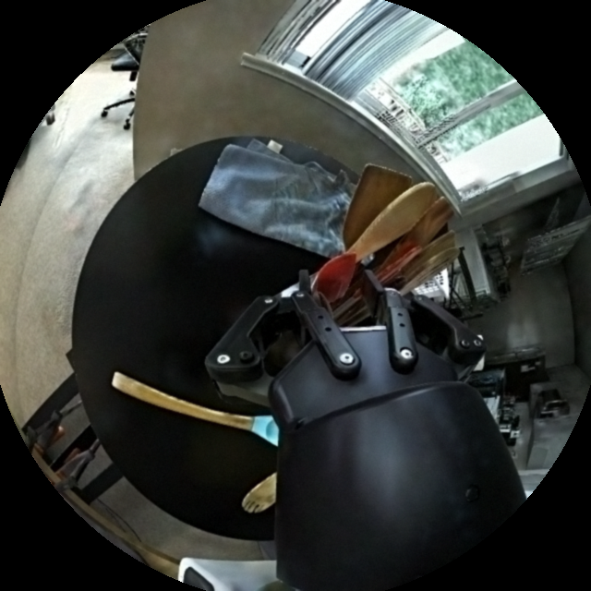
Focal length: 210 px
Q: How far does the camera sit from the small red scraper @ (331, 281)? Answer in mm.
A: 188
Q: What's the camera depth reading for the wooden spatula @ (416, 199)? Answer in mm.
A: 145
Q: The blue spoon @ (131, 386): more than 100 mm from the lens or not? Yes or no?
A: Yes
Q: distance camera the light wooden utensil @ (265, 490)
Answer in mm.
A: 254
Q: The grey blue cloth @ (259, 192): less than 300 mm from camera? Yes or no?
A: No
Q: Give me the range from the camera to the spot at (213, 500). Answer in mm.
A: 210
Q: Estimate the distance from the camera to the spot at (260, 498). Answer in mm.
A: 246
